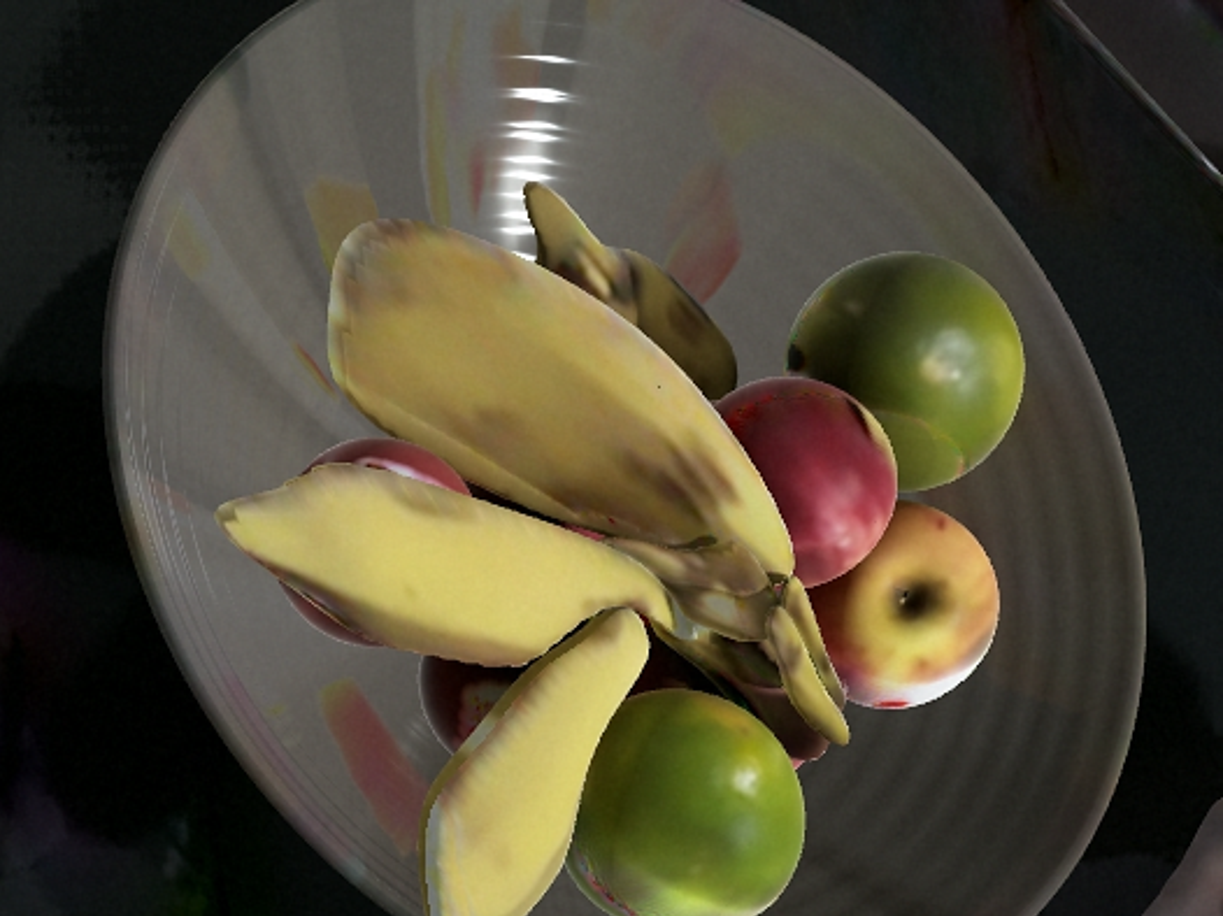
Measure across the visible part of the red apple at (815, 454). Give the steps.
True size ~ 6.1 cm
Edges: (781, 376), (861, 560)
Size in the image = sqrt((861 - 781)**2 + (560 - 376)**2) = 201 px
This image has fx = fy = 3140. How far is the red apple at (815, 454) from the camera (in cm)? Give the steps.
Distance = focal length * true size / size in the image = 3140 * 6.1 / 201 = 95.3 cm
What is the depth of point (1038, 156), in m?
1.182
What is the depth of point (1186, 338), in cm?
118.1
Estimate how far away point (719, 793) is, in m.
0.883
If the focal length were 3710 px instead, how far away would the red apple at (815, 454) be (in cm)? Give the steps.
Distance = focal length * true size / size in the image = 3710 * 6.1 / 201 = 112.6 cm
